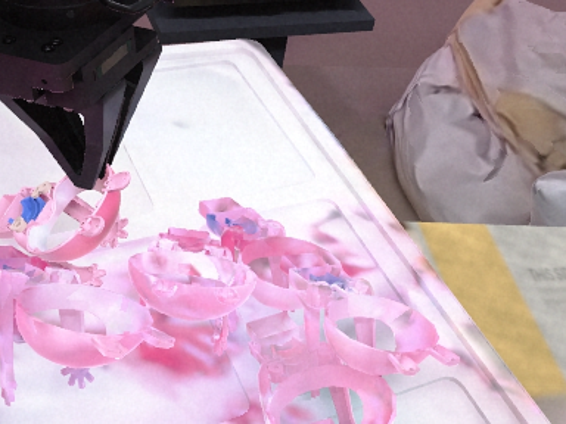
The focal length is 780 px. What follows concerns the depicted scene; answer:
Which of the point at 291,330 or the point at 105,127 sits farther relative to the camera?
the point at 291,330

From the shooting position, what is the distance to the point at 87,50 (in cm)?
32.5

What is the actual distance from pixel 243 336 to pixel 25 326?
14.6 cm

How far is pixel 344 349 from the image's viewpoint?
13.89 inches

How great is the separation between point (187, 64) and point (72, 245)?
0.858 ft

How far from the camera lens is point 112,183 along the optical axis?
0.389 meters

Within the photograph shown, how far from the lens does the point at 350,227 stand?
1.644ft

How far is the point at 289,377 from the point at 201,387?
59mm

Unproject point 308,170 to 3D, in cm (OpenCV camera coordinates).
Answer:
(1.8, -2.9, 53.8)

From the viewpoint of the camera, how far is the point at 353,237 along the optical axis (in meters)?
0.496

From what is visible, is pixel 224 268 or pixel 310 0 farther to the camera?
pixel 310 0

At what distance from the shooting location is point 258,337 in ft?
1.313

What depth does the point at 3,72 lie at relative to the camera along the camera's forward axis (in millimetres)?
323

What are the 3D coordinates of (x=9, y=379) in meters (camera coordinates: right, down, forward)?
(-0.111, 0.068, 0.318)

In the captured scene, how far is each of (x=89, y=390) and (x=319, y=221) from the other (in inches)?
7.26

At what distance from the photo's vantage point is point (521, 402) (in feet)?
1.357

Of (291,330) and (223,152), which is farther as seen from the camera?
(223,152)

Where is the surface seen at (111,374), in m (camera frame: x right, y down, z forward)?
(-0.087, 0.083, 0.398)

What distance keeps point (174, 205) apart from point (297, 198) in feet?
0.262

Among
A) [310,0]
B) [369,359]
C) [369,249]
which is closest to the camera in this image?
[369,359]

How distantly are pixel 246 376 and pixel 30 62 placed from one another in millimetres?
190

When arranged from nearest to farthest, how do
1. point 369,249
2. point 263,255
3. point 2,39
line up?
point 2,39, point 263,255, point 369,249

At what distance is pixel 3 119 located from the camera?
527 mm
